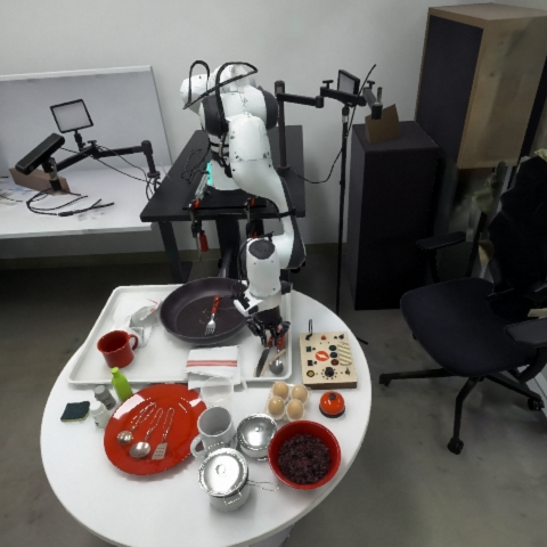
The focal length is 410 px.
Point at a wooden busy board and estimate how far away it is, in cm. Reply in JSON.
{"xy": [316, 359], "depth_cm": 117.3}
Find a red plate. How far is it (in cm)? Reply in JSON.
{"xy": [176, 447], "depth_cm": 100.5}
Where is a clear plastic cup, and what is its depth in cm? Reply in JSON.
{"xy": [218, 384], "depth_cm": 108.7}
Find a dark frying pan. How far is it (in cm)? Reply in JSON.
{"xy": [193, 311], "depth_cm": 140.7}
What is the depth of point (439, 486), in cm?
160.7
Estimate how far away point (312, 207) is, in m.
2.76
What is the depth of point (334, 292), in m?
2.62
